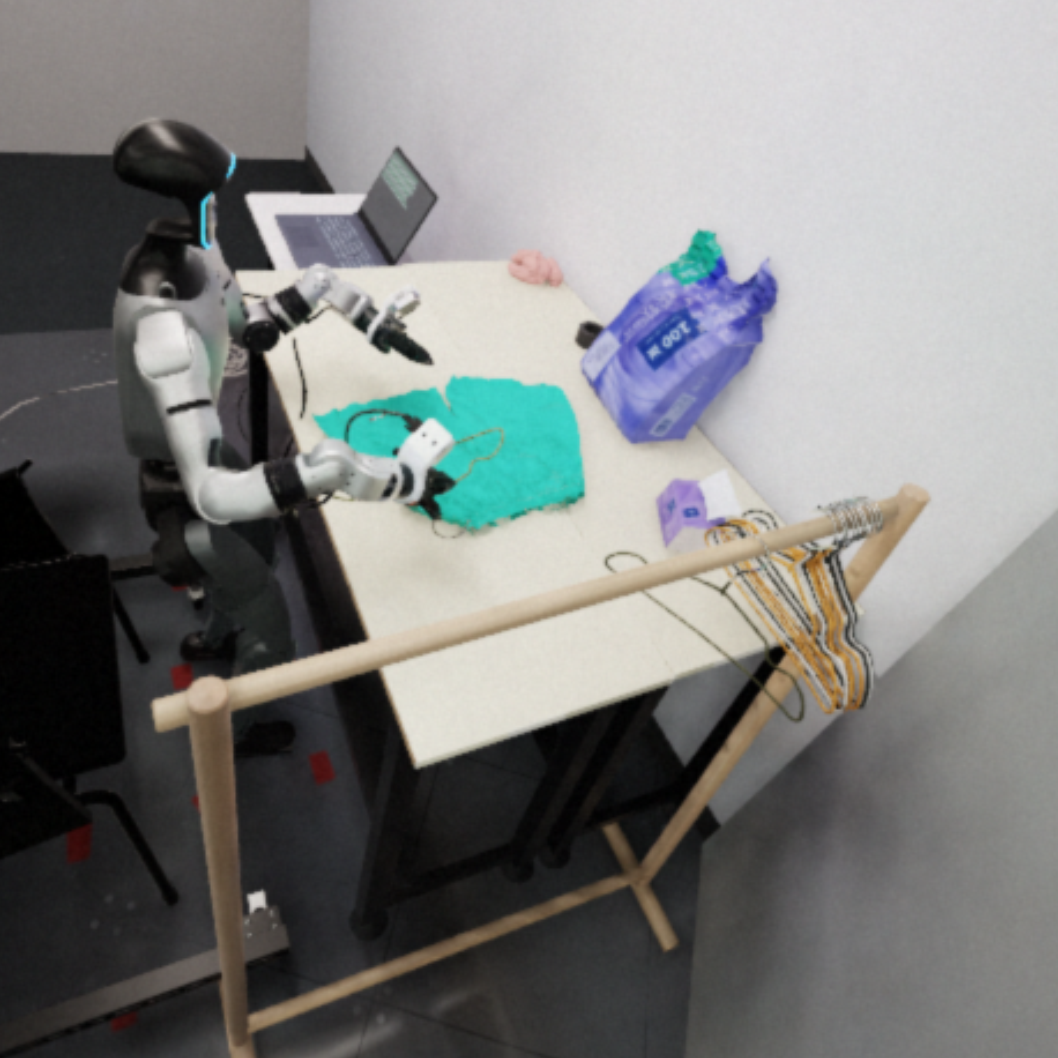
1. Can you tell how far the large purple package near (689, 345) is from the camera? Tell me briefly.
Somewhere near 4.5 ft.
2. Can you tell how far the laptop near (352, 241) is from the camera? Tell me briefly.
Somewhere near 7.3 ft.
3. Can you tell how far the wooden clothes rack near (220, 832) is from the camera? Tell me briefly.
Somewhere near 2.3 ft.
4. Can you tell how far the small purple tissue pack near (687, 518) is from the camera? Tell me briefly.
Somewhere near 4.1 ft.
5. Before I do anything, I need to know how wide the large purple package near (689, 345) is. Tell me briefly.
Somewhere near 1.1 ft.
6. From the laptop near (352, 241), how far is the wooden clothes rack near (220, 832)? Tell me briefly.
6.0 ft or so.
